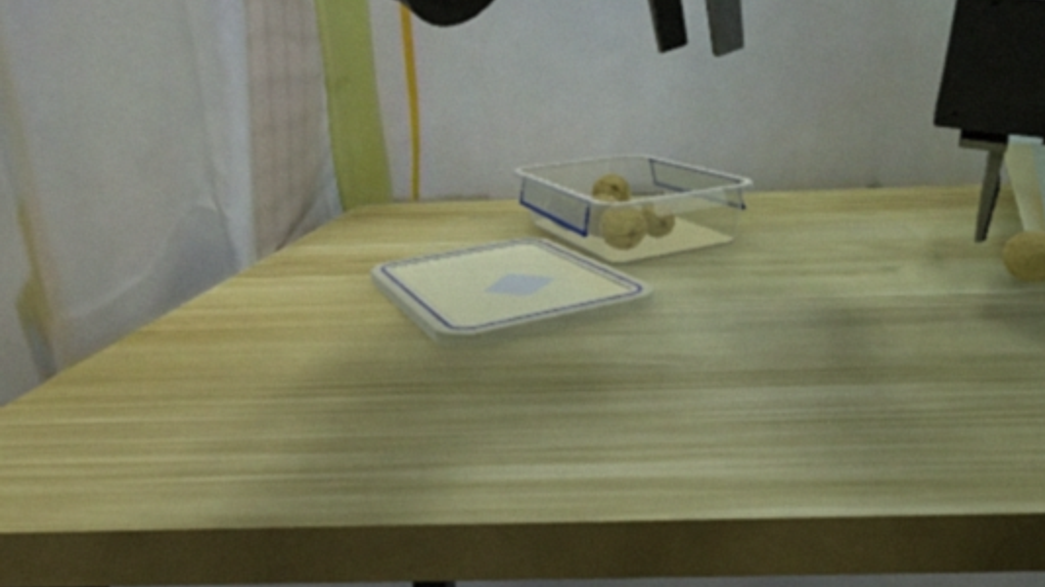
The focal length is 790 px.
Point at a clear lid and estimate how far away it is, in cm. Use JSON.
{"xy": [582, 290], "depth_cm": 53.5}
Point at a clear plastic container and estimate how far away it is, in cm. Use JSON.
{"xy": [678, 218], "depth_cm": 62.3}
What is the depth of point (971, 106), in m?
0.46
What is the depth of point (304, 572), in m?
0.30
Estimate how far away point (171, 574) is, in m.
0.31
